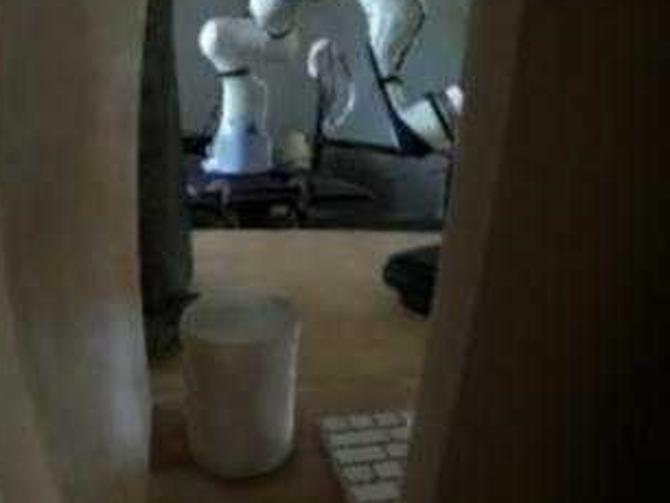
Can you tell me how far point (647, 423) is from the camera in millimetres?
137

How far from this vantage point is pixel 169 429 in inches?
12.75

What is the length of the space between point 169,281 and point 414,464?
1.384ft

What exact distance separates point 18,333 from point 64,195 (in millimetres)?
52

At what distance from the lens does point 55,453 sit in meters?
0.11

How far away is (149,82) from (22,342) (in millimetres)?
386

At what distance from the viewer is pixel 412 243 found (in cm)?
90.3

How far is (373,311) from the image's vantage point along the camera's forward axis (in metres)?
0.59

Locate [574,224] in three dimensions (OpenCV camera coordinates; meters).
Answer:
(0.052, -0.007, 0.106)

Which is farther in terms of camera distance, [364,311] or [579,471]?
[364,311]

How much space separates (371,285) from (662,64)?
23.20 inches

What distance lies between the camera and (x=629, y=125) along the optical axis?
101mm

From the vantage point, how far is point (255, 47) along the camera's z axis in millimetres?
1187

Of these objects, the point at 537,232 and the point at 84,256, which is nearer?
the point at 537,232

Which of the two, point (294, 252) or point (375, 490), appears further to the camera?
point (294, 252)

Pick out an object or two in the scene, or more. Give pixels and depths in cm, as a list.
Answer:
- white cylinder (248,388): 26.6 cm

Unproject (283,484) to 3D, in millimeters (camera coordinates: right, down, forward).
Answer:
(-33, 136, 283)

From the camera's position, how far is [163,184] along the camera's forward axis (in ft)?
1.54
